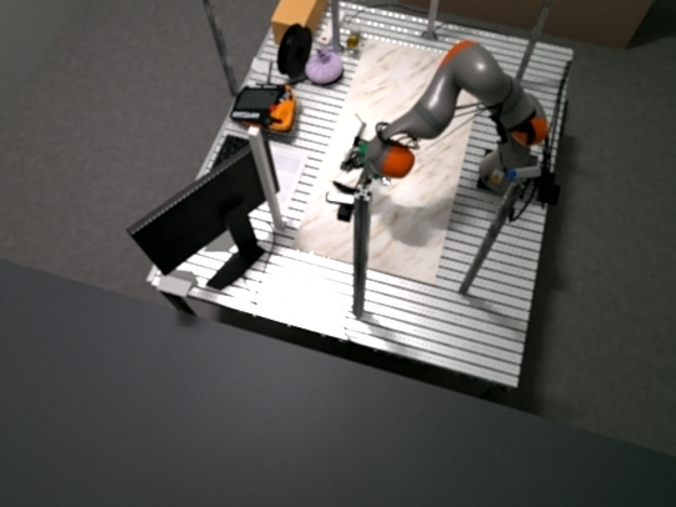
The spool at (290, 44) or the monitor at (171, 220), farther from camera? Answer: the spool
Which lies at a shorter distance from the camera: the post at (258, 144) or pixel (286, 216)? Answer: the post at (258, 144)
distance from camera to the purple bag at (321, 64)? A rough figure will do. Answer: 2.5 m
